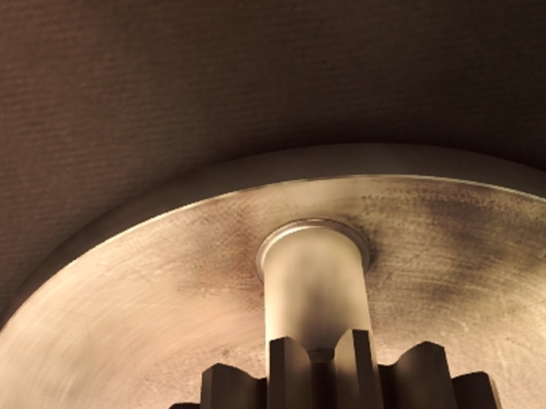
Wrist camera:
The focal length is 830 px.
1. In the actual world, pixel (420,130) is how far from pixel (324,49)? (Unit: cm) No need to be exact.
2 cm
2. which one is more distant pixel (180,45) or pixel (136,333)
Pixel (136,333) is more distant.
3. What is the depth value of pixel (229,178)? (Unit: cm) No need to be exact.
The depth is 12 cm.
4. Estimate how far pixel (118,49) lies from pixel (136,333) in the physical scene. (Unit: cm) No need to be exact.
roughly 5 cm
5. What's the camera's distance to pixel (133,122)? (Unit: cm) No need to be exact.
Maybe 12 cm.
